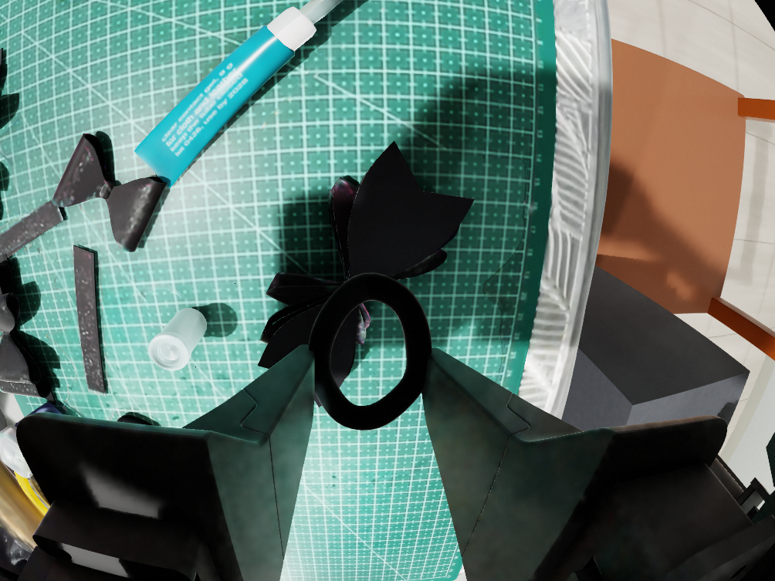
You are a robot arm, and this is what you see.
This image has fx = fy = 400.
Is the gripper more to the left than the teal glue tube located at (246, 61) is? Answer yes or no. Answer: No
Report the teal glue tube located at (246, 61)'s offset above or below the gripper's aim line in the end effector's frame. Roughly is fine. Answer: In the wrist camera image, the vertical offset of the teal glue tube located at (246, 61) from the gripper's pointing line is 9 cm up.
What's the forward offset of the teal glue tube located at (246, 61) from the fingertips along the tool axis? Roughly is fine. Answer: Along the tool axis, the teal glue tube located at (246, 61) sits beyond the tool tip by 4 cm.
